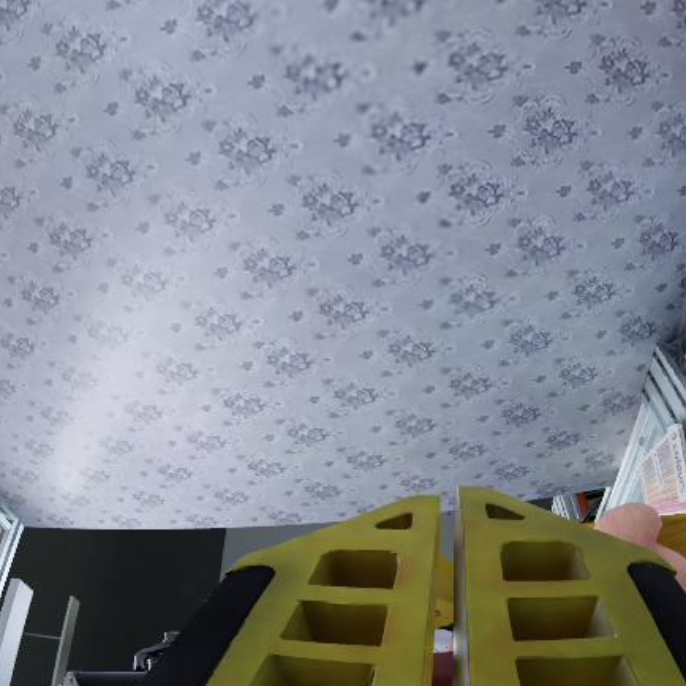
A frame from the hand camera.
Under 50 cm from the camera, the surface at 11,549? no
Depth reading at the surface at 56,228? 48.7 cm
Which sits closer to the camera, the surface at 133,683 or the surface at 157,288, in this frame? the surface at 133,683
Estimate the camera's range to the surface at 446,198. 46.9 cm
how far is it the surface at 11,549 to the surface at 133,683 75.2 cm
